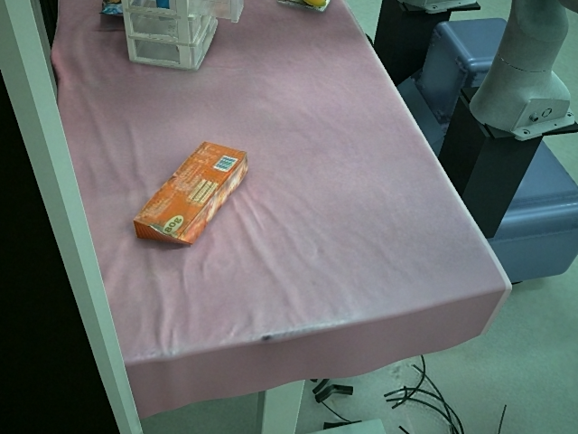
Prompt: How long would a straight line from the orange box at pixel [227, 168] to the spot at [274, 411] be?
Response: 1.7 ft

Prompt: camera distance: the spot at [421, 42] less than the spot at [485, 145]? True or false?
Response: false

Prompt: Estimate depth: the spot at [174, 40].
Response: 4.2 ft

Prompt: What depth would a depth sensor at the camera report for the orange box at pixel [227, 168]?
Response: 3.5 ft

Prompt: What's the distance from my viewpoint to the spot at [274, 411]?
Response: 4.1 ft

